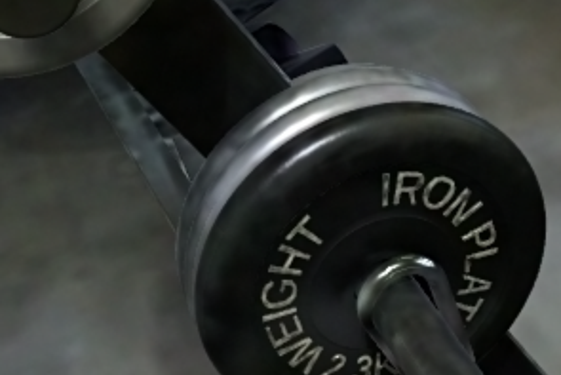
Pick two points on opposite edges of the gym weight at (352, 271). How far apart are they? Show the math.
True span: about 16.0 cm
Edges: (213, 365), (524, 157)
Span in the image = sqrt((524 - 213)^2 + (365 - 157)^2) = 374 px
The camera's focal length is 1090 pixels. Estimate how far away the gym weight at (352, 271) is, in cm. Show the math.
Distance from the camera = focal length * true span / span in the image = 1090 * 16.0 / 374 = 46.6 cm
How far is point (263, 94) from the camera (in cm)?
46.7
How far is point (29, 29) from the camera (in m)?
0.251
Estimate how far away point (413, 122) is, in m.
0.434
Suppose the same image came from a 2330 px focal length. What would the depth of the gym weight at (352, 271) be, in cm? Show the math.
Distance from the camera = focal length * true span / span in the image = 2330 * 16.0 / 374 = 99.7 cm
